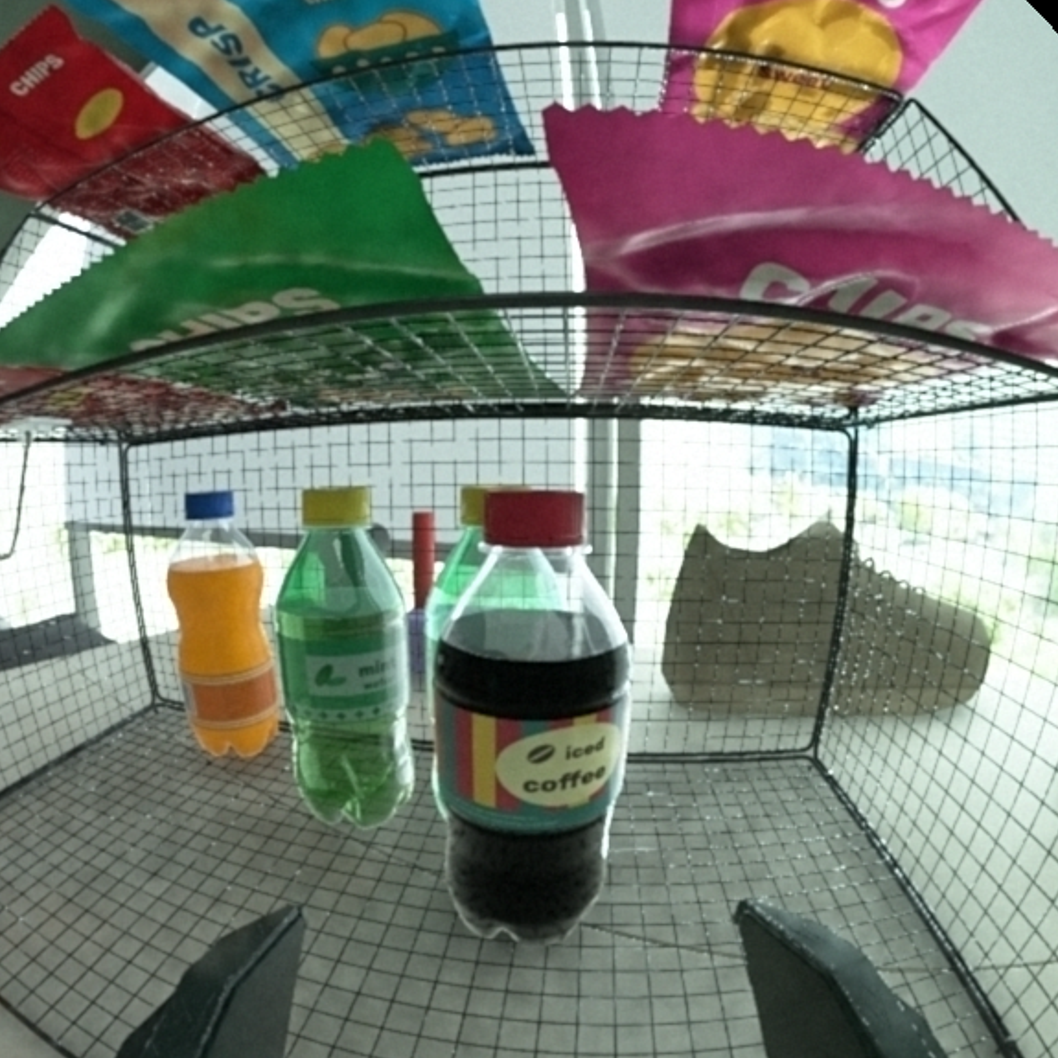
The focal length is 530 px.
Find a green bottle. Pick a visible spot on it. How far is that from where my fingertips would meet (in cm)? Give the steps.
Where the fingertips would meet: at (525, 932), depth ≈ 7.9 cm
Green bottle: at (348, 711), depth ≈ 21.8 cm
Forward = object depth − fingertip depth = 21.8 − 7.9 = 13.9 cm
Right of the fingertips ≈ -6.7 cm
Down from the fingertips ≈ -0.1 cm
Total distance = √(forward² + right² + down²) = √(13.9² + (-6.7)² + (-0.1)²) = 15.4 cm
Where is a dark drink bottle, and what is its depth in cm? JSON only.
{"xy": [545, 749], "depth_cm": 13.9}
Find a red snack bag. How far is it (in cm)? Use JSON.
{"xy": [122, 113], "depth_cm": 14.9}
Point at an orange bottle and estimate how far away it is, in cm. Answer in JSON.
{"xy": [207, 600], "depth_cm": 26.9}
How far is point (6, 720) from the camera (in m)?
0.30
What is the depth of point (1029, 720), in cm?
27.9
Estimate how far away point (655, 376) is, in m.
0.20
